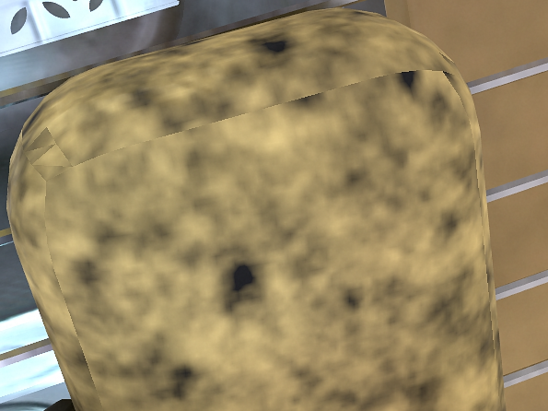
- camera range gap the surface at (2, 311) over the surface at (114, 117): 0.20 m
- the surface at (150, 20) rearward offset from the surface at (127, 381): 0.33 m
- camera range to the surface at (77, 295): 0.09 m
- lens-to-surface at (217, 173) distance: 0.09 m
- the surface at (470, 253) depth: 0.10 m
